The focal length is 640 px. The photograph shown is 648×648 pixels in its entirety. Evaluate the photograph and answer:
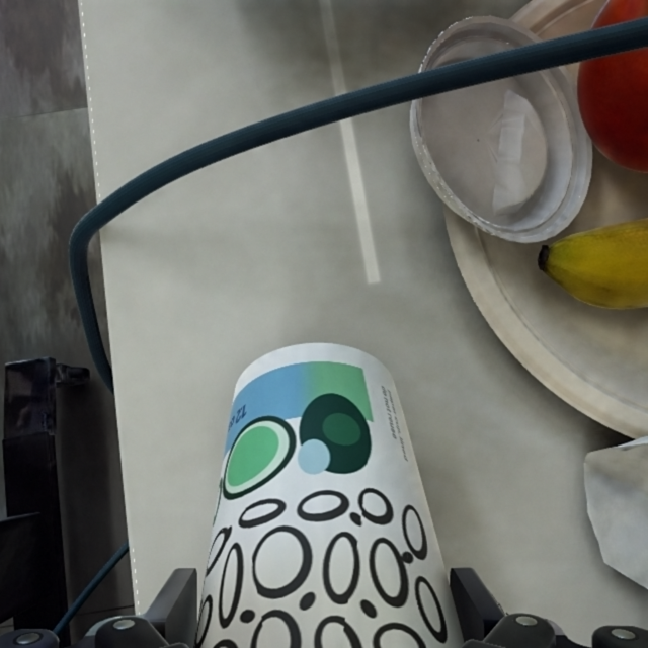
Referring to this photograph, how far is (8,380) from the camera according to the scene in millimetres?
1002

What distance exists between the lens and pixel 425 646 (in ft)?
0.48

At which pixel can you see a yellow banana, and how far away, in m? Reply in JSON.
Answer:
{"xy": [595, 274], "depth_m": 0.253}

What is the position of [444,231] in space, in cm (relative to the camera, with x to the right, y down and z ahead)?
(5.4, -4.1, 28.6)

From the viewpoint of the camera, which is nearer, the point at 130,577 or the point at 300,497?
the point at 300,497

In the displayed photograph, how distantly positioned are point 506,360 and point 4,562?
0.79 meters

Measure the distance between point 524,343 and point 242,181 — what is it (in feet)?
0.47

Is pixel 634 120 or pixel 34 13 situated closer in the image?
pixel 634 120

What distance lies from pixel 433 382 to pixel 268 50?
174 millimetres

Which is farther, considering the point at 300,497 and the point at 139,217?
the point at 139,217

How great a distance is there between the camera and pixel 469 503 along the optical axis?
0.866ft

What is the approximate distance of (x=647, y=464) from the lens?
0.829 feet

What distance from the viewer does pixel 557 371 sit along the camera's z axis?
0.25 metres

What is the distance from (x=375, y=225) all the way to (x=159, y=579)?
175 millimetres

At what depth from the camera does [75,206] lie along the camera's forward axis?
1.21 metres

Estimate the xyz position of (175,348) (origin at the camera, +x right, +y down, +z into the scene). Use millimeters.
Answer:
(-64, 11, 277)

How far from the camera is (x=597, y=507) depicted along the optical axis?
0.26 m

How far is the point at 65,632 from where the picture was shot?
3.060ft
